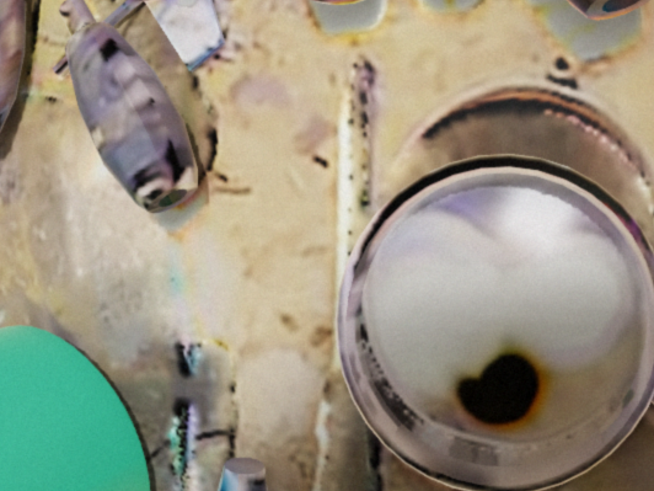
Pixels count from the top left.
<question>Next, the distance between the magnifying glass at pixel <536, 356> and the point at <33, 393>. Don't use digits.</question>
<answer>seven centimetres</answer>
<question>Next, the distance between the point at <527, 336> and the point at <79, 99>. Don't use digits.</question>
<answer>seven centimetres</answer>
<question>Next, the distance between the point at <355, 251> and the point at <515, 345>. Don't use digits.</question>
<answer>two centimetres</answer>
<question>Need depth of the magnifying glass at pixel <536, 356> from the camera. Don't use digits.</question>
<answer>seven centimetres</answer>
